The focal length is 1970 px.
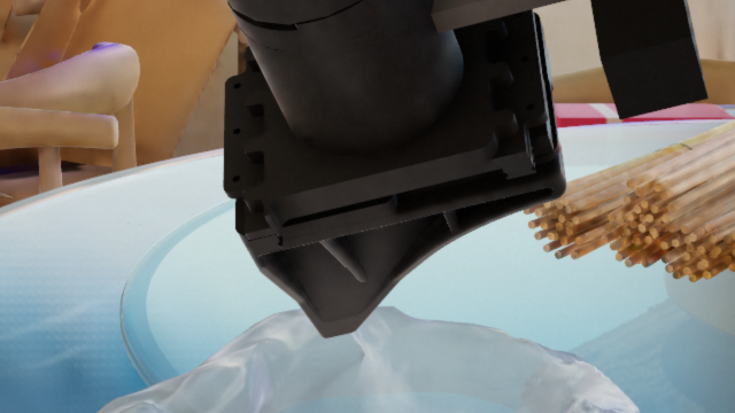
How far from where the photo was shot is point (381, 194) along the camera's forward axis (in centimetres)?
58.1

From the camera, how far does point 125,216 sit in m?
1.379

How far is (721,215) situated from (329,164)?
1.837 feet

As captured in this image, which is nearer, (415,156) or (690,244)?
(415,156)

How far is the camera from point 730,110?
1.788 meters

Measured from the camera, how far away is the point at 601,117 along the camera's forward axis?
164.0 centimetres

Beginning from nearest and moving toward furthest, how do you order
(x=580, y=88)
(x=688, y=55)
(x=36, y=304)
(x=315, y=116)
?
(x=688, y=55)
(x=315, y=116)
(x=36, y=304)
(x=580, y=88)

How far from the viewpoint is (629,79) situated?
53.8cm

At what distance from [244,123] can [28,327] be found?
530mm

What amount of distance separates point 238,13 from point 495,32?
87mm

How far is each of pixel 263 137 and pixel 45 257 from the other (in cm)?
69.2

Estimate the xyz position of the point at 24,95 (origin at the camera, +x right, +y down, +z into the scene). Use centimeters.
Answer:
(-39.1, -12.6, 224.6)

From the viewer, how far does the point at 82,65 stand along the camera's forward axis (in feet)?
7.627

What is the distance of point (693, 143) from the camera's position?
1.282 metres

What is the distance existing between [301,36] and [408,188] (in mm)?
62

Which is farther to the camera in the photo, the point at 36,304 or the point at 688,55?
the point at 36,304

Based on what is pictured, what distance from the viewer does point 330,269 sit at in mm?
641

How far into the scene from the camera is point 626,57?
531mm

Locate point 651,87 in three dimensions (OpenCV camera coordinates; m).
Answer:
(0.078, -0.033, 0.540)

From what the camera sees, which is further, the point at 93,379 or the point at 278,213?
the point at 93,379

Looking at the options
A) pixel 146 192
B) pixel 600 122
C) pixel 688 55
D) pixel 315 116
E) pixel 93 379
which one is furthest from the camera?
pixel 600 122

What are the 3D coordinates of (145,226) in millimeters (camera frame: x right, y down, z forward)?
(-152, 14, 1349)

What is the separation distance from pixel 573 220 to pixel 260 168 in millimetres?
555
